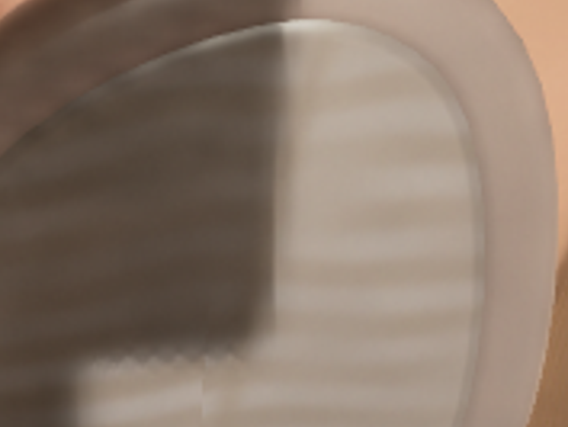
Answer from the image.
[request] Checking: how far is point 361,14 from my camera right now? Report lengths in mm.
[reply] approximately 75 mm
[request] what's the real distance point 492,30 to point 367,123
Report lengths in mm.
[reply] approximately 12 mm
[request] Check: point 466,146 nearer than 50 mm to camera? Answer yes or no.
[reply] no
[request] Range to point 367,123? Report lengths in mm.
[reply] approximately 78 mm
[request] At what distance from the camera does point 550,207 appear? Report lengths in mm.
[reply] approximately 85 mm
